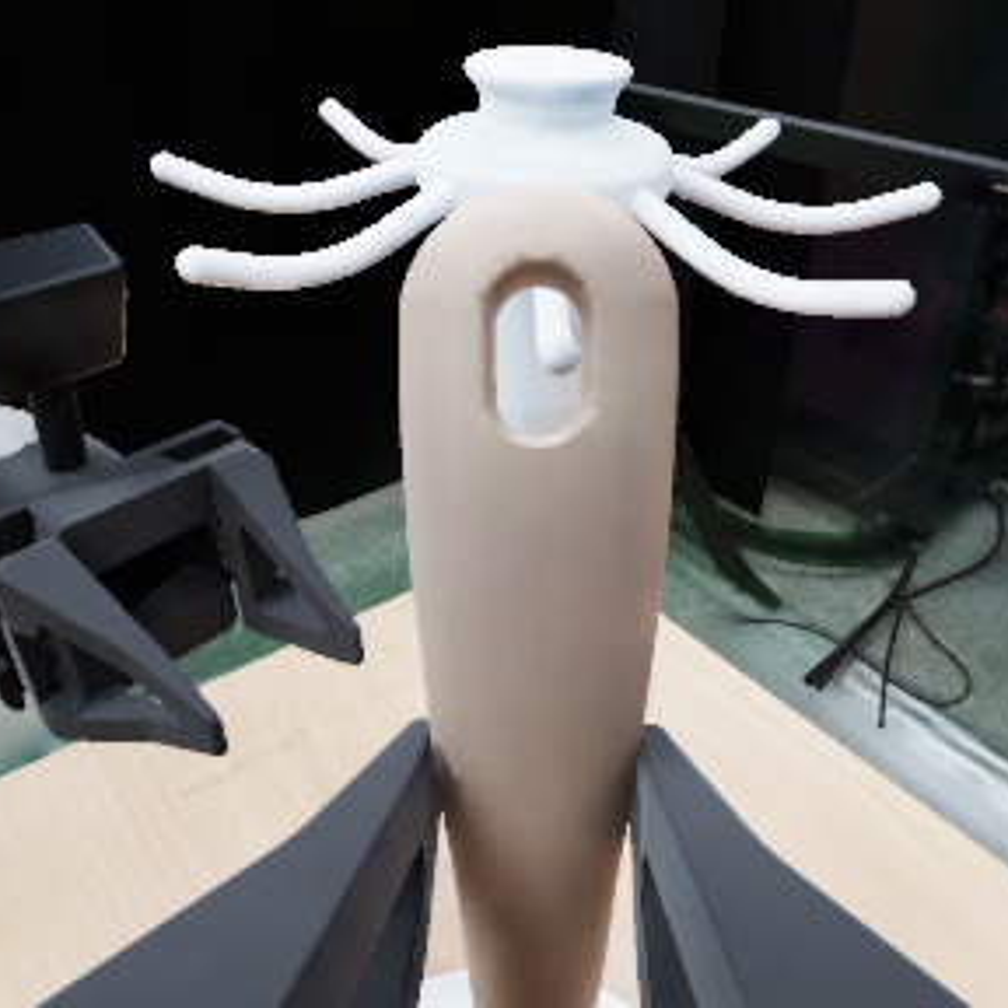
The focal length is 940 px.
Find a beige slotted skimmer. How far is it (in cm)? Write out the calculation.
Pixel: (516, 663)
Endpoints: (413, 595), (661, 595)
Apparent span = 661 - 413 = 248 px
Actual span ≈ 2.4 cm
Distance from the camera = focal length · actual span / apparent span = 940 · 2.4 / 248 = 9.1 cm
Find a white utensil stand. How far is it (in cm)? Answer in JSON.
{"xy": [572, 127], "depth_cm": 12.9}
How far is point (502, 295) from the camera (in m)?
0.08
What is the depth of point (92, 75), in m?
1.08
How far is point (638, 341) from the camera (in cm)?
7.7
